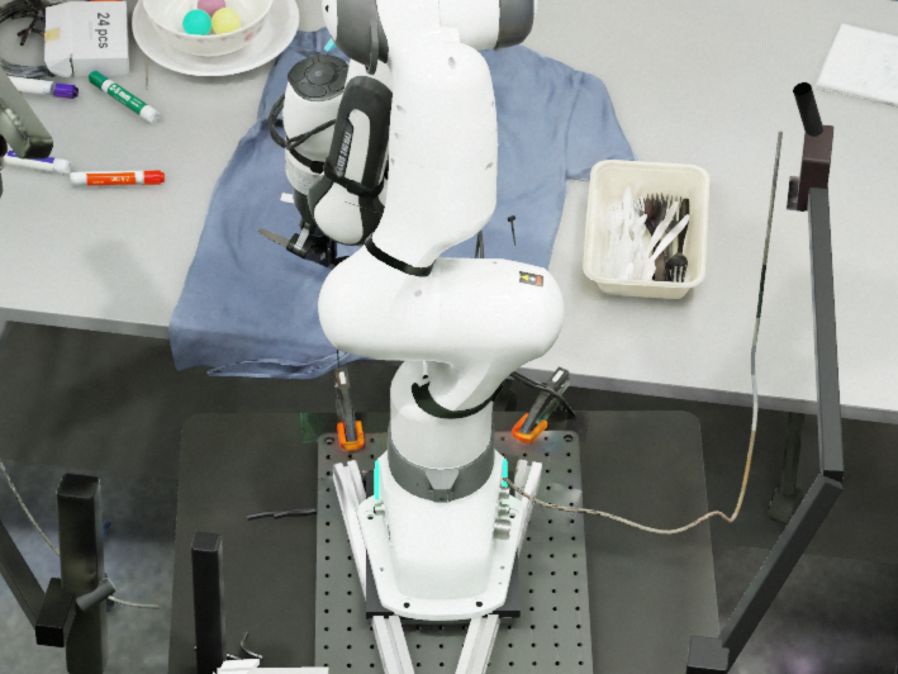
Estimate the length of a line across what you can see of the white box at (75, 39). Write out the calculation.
True size ~ 11.3 cm
Opposite edges: (44, 39), (127, 39)
Size in pixels = 127 - 44 = 83 px
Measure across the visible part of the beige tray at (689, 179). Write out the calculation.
True size ~ 15.2 cm
Opposite edges: (586, 225), (707, 233)
Size in pixels = sqrt((707 - 586)**2 + (233 - 225)**2) = 121 px
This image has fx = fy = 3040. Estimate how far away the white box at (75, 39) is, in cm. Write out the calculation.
Distance from the camera = focal length * true size / size in pixels = 3040 * 11.3 / 83 = 413.9 cm
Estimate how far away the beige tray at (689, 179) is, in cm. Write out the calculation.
Distance from the camera = focal length * true size / size in pixels = 3040 * 15.2 / 121 = 381.9 cm
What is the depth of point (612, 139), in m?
3.994
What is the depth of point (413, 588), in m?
3.345
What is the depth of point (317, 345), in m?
3.753
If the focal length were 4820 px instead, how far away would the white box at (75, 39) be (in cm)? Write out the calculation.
Distance from the camera = focal length * true size / size in pixels = 4820 * 11.3 / 83 = 656.2 cm
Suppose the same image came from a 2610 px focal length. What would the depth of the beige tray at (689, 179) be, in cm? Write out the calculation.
Distance from the camera = focal length * true size / size in pixels = 2610 * 15.2 / 121 = 327.9 cm
